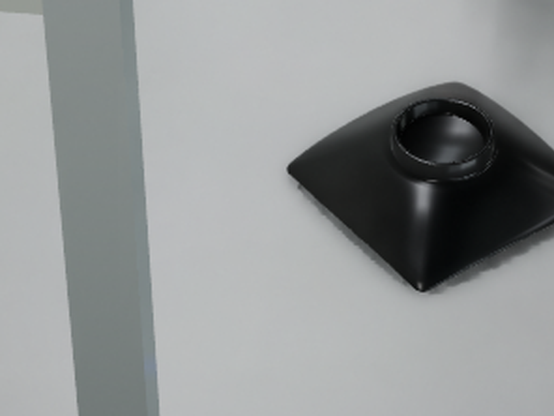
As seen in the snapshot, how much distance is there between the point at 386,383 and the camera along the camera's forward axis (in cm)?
292.4

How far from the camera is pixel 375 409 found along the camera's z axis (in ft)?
9.520

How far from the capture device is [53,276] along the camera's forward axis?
3.019 metres

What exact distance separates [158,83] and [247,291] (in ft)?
0.959

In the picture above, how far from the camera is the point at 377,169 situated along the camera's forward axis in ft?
10.043

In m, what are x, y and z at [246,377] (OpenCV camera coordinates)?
(-0.026, 0.145, 2.929)

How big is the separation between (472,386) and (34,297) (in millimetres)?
395

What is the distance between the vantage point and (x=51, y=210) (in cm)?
308.2

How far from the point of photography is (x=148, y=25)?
3.273m

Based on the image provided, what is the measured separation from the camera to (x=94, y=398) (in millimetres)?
1498

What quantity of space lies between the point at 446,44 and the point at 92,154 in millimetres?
1874

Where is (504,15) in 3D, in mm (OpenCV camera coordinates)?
(219, -185, 3284)

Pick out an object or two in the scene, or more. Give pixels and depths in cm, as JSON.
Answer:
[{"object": "square plate", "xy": [435, 205], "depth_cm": 302.8}]

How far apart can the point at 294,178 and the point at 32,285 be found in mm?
267

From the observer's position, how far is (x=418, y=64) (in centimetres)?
323.1
